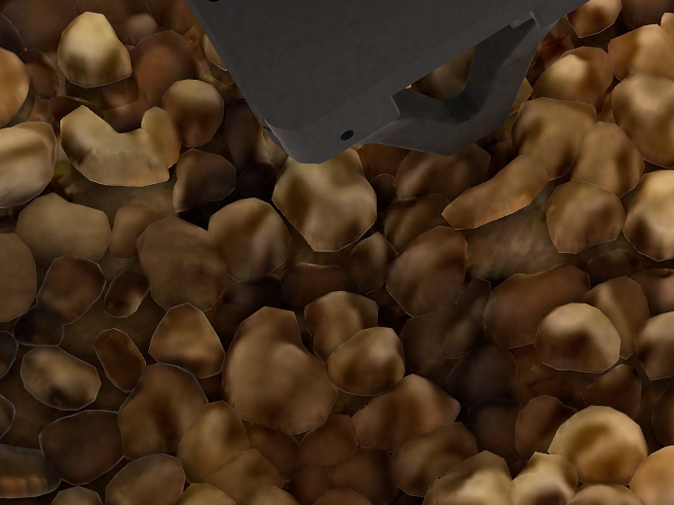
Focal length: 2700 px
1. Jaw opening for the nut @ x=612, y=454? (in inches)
0.6 inches
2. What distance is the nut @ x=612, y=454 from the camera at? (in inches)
19.4 inches
